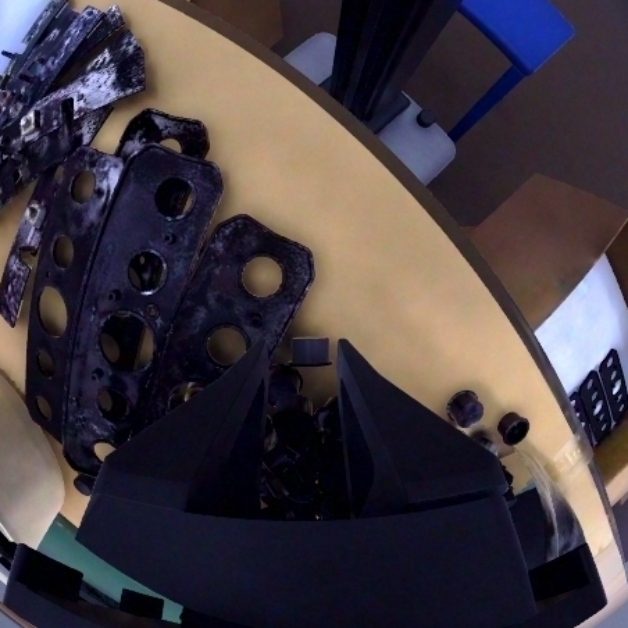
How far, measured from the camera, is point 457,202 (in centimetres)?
83.6

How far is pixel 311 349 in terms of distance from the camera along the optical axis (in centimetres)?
13.4

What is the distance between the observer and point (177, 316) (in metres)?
0.134

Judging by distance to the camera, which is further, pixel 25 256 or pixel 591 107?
pixel 591 107

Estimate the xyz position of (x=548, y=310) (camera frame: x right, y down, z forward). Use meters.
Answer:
(0.231, -0.003, 0.249)

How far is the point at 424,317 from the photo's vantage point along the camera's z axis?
0.150 metres

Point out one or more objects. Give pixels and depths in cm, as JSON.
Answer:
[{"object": "black plate", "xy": [113, 253], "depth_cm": 12.3}]

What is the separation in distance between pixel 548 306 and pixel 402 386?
0.212 metres

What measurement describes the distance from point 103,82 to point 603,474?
77.7 cm

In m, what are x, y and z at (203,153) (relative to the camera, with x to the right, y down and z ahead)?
(-0.051, -0.074, 0.126)

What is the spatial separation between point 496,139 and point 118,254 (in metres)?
1.090

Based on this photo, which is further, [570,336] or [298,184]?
[570,336]

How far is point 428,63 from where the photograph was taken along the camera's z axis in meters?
0.725

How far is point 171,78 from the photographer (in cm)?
11.9

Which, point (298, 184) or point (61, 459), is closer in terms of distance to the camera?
point (298, 184)

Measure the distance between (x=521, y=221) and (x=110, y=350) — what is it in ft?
1.399

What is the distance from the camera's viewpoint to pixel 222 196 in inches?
5.33

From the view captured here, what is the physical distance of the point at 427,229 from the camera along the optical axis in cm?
14.0
